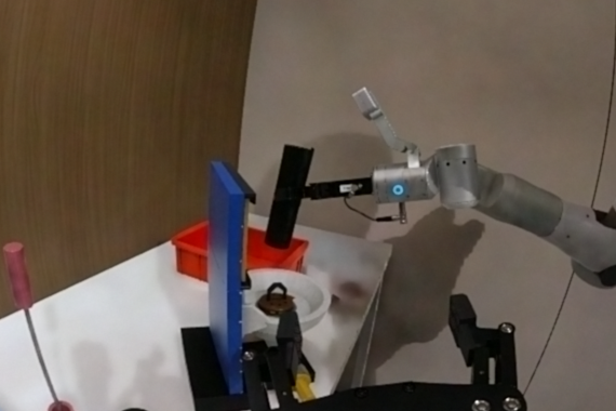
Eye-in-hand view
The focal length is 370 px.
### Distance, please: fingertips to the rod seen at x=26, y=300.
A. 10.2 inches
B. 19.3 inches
A

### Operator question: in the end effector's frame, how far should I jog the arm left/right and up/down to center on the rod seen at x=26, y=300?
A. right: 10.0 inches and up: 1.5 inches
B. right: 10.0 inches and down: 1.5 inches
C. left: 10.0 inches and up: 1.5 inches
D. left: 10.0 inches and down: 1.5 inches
D

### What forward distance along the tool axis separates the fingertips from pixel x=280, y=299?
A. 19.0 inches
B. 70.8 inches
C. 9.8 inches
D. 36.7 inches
C

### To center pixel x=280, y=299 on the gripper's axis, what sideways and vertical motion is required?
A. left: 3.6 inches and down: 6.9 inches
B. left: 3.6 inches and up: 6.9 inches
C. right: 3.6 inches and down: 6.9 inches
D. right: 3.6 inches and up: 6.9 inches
A

